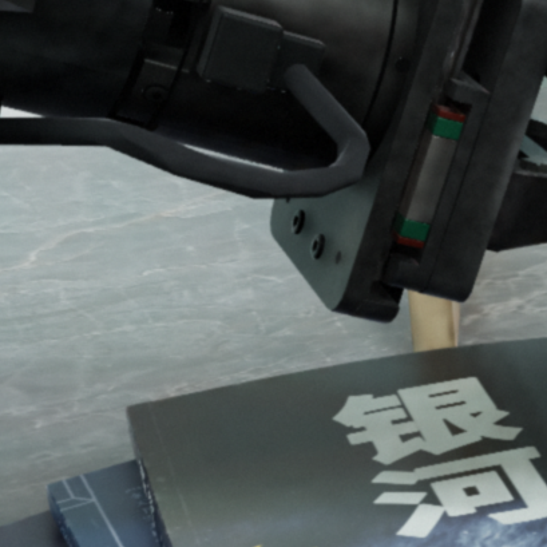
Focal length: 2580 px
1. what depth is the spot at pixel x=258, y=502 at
632 mm
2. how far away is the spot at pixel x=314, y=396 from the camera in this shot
686 mm
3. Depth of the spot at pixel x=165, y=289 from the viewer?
883 mm
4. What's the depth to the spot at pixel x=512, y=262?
871 mm
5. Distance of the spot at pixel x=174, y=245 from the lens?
928 mm
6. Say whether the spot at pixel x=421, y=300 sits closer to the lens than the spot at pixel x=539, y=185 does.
Nope
